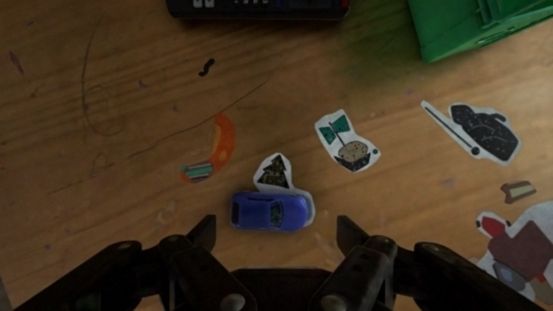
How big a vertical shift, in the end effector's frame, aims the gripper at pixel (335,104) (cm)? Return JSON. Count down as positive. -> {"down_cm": -9.6}
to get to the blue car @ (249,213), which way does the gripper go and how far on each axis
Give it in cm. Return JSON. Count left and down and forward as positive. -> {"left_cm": 2.3, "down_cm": -0.2, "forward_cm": 0.6}
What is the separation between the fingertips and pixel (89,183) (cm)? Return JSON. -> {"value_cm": 18.1}
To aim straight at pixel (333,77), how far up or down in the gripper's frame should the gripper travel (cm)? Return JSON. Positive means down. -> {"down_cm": -12.0}
